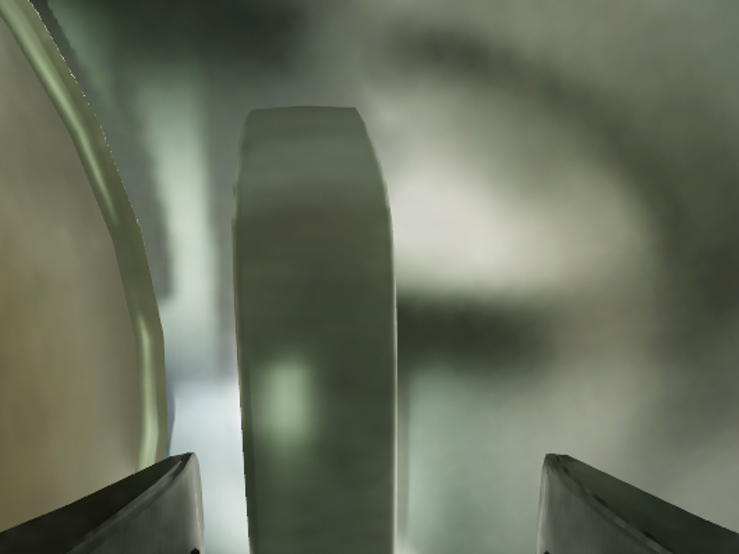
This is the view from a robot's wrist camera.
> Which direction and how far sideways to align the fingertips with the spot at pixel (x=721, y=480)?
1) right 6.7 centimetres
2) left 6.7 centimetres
1
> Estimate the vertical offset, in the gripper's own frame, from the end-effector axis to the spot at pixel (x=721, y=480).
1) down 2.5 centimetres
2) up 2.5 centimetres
1
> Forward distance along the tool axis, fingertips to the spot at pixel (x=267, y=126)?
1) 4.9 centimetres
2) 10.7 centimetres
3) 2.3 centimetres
3
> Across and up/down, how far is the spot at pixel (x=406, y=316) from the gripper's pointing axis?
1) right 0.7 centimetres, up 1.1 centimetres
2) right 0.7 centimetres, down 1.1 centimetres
1
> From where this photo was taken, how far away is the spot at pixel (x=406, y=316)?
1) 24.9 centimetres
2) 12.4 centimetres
2
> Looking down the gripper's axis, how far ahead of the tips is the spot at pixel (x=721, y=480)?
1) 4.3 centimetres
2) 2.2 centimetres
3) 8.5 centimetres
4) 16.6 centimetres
1
